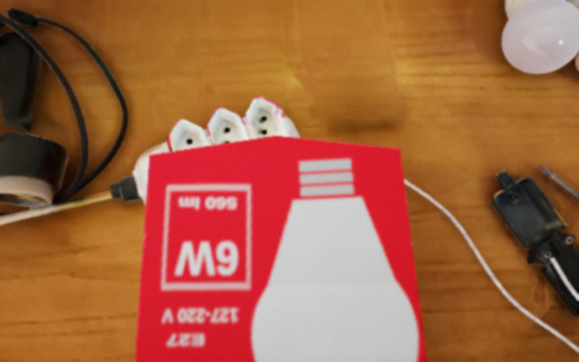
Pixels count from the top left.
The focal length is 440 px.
The surface at column 23, row 149 appears at a camera distance of 11 inches.
Comparing the surface at column 284, row 83 with the surface at column 75, row 282, the nearer to the camera is the surface at column 75, row 282.
Going straight from the surface at column 75, row 282 to the surface at column 174, row 342 covers 9 inches.
A string stretched from the surface at column 564, row 285 to the surface at column 165, row 318 would measure 12 inches.
The surface at column 165, row 318 sits 3 inches from the camera.
From the viewpoint of this photo, the surface at column 567, row 121 is 13 inches away.
